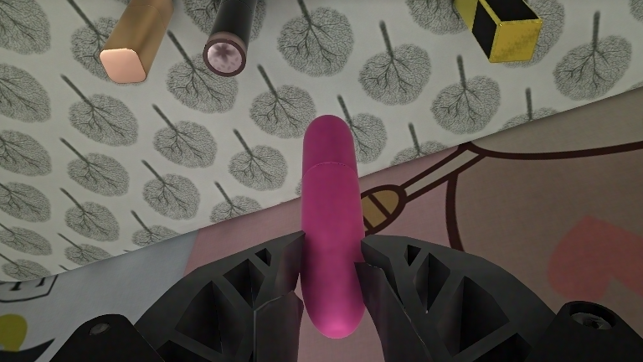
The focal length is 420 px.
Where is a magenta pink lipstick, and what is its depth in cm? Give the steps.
Location: (321, 138)
Endpoints: (303, 149), (354, 145)
Size in the image = sqrt((354 - 303)^2 + (149 - 145)^2) = 51 px
Physical size ≈ 1.8 cm
Distance = focal length * physical size / size in the image = 420 * 1.8 / 51 = 14.8 cm
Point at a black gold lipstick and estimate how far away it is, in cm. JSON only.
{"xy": [470, 7], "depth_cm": 23.9}
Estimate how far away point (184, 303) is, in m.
0.08
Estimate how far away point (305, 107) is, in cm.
32.4
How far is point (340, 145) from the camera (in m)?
0.14
